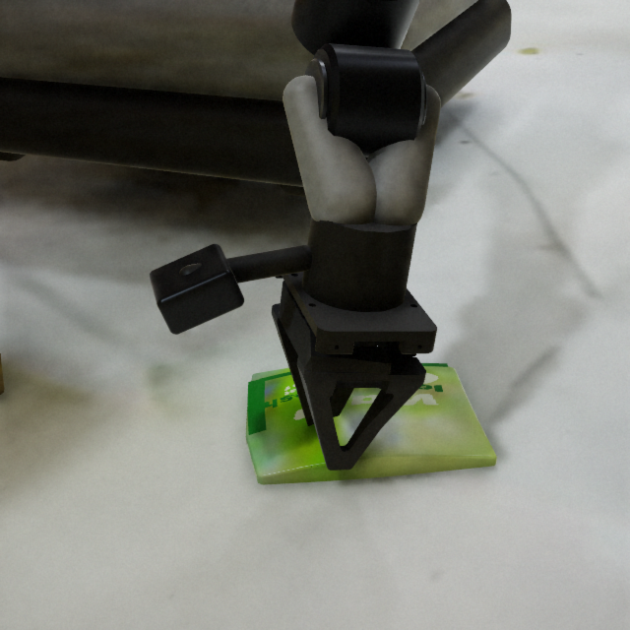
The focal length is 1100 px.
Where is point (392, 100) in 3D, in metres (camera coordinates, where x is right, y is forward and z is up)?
(0.040, 0.564, 0.110)

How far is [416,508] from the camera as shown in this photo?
0.61m

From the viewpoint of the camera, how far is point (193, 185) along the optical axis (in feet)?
3.53

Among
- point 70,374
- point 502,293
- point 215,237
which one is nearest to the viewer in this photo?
point 70,374

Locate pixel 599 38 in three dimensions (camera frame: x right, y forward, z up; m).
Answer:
(0.389, 1.504, 0.377)

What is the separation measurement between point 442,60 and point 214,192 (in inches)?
9.84

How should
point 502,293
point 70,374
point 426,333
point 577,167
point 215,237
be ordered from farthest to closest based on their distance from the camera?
point 577,167
point 215,237
point 502,293
point 70,374
point 426,333

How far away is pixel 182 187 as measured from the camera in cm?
107.3

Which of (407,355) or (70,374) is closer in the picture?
(407,355)

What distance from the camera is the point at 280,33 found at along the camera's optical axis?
0.86m

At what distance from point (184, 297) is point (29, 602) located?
174mm

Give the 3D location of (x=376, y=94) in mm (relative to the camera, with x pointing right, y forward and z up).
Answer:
(31, 561, 112)

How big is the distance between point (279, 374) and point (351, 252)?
17.9 cm

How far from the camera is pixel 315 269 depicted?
581mm

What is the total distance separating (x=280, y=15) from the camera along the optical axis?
0.86 meters

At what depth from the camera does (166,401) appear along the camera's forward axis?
72.5 cm

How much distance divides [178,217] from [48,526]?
0.44 m

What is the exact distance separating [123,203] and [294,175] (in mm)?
220

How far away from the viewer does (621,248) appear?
2.962 ft

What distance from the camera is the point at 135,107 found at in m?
0.94

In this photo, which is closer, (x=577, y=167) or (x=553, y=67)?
(x=577, y=167)

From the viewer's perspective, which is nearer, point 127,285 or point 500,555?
point 500,555

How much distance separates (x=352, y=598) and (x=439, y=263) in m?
0.40
